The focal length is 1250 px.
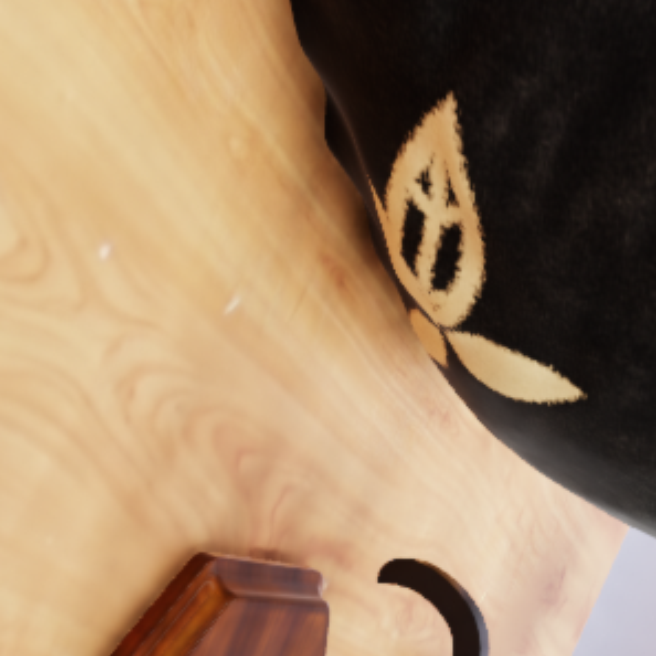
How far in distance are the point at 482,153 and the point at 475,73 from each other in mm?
18

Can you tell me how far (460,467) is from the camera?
1.907ft

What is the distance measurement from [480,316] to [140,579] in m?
0.129

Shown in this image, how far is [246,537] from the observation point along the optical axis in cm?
41.8

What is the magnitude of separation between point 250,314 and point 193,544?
0.247 ft

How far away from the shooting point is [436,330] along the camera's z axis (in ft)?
1.209

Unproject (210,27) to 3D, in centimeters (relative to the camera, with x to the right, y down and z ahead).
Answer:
(-2.9, -7.4, 31.6)

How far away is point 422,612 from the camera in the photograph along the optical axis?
604 mm

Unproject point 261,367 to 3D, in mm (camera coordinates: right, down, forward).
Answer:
(-21, 13, 391)

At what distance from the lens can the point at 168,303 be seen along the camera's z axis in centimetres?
33.7

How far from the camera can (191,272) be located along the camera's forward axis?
1.120ft

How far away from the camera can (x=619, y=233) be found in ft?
0.951

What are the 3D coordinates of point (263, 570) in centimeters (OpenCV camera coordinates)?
(-2.2, 8.2, 41.6)

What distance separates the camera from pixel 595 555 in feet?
2.949

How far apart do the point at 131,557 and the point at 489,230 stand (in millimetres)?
142

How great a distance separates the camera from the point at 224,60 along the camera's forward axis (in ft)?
1.067

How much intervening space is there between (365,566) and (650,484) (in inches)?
7.71
